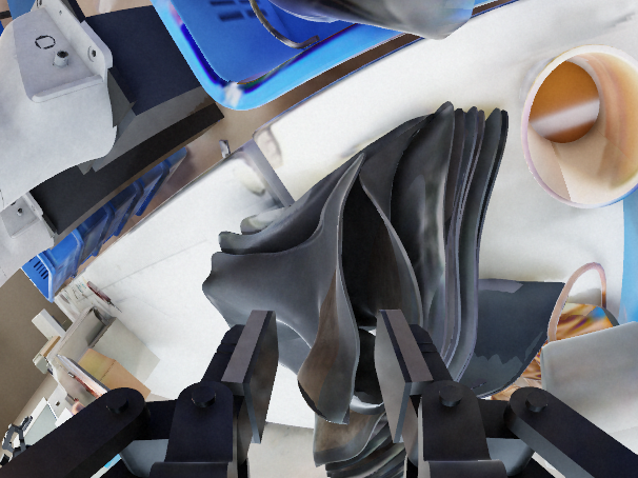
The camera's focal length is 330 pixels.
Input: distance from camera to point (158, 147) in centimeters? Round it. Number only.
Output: 79
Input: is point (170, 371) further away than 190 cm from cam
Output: No
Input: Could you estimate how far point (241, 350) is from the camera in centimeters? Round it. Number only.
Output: 8
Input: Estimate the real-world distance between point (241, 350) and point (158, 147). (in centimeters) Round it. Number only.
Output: 87
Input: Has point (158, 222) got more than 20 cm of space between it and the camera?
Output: Yes
